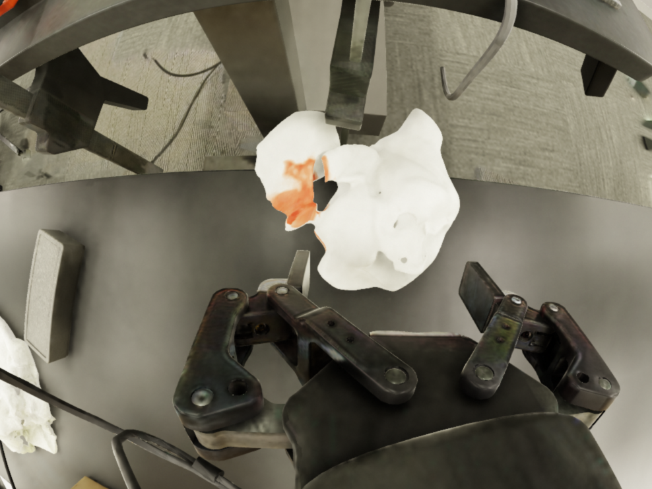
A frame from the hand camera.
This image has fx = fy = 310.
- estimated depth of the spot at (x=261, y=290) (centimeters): 12.3
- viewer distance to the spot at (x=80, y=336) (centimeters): 22.5
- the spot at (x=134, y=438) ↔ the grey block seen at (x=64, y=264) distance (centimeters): 17.2
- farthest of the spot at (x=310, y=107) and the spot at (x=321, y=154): spot at (x=310, y=107)
